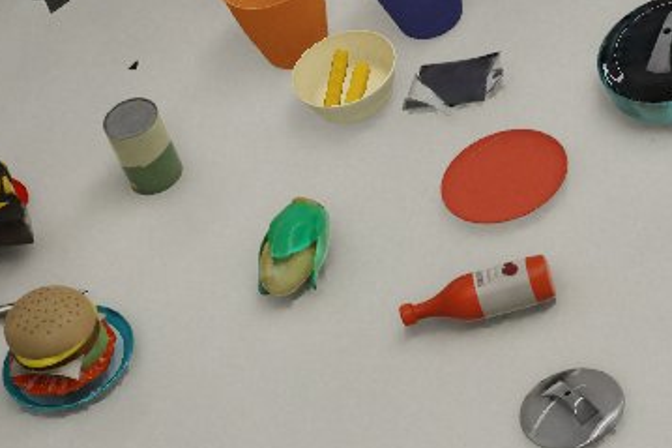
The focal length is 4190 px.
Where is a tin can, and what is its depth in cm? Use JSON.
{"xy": [148, 154], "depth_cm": 313.3}
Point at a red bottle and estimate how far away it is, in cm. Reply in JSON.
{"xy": [474, 304], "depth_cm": 294.7}
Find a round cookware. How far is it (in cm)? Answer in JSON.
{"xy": [661, 29], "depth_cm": 308.3}
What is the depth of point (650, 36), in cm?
308.1
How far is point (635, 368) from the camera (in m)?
2.892
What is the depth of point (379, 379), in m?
2.952
